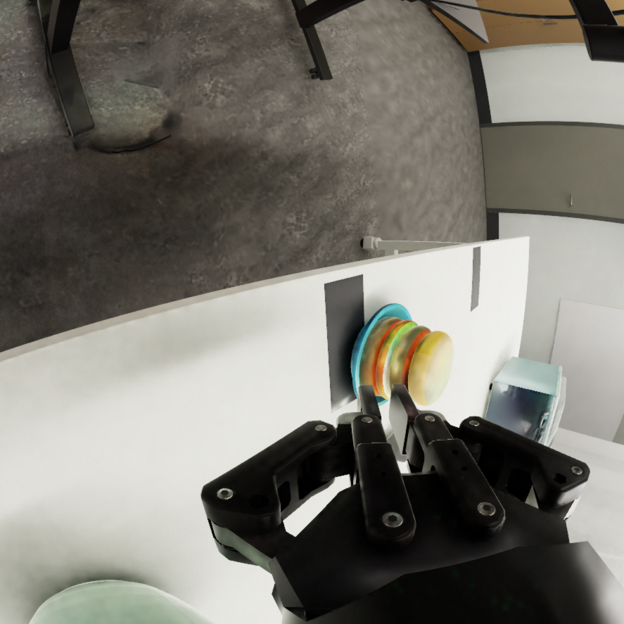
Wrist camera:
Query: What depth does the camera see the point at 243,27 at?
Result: 861 millimeters
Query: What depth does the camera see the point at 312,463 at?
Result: 112 millimeters
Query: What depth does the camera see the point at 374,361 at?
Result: 243 millimeters
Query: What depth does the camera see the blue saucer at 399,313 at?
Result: 282 millimeters
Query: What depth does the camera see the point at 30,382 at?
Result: 99 millimeters
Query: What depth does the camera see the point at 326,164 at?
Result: 1292 millimeters
